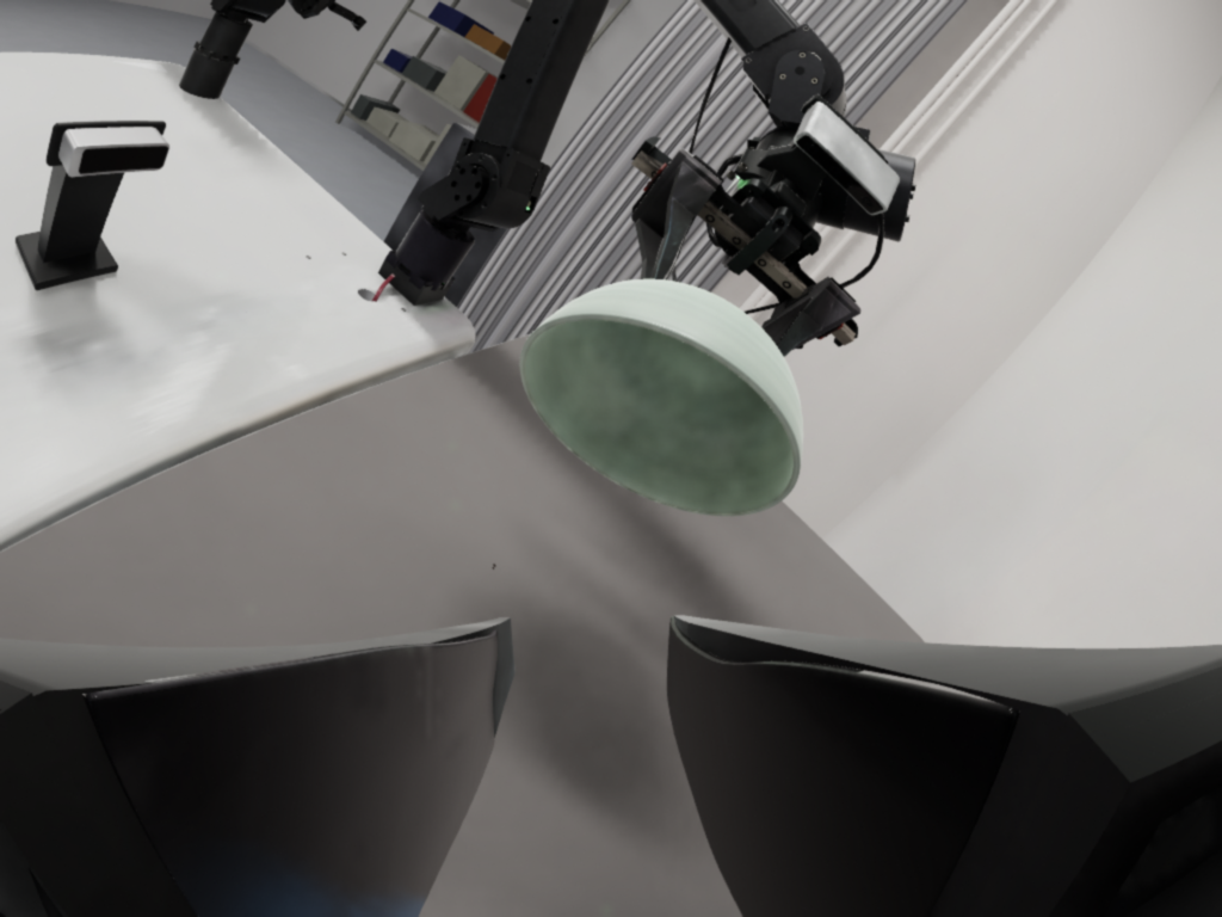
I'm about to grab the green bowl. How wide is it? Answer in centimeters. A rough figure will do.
approx. 12 cm
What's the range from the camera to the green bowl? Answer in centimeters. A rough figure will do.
approx. 30 cm
